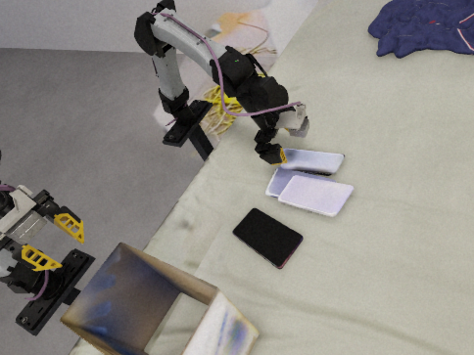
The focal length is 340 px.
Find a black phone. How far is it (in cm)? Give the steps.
Position in the image: (256, 235)
Opposite edges: (255, 251), (278, 221)
Apparent span = √((278 - 255)² + (251 - 221)²) = 38 px
Actual span ≈ 9.2 cm
Distance = focal length × actual span / apparent span = 340 × 9.2 / 38 = 82.3 cm
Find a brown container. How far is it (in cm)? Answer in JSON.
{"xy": [124, 308], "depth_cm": 65.4}
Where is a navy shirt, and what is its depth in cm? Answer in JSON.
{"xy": [420, 30], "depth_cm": 111.4}
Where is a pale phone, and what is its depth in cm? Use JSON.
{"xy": [319, 160], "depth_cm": 89.5}
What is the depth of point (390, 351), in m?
0.594
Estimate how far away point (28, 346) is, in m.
1.329
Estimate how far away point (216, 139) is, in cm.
181.5
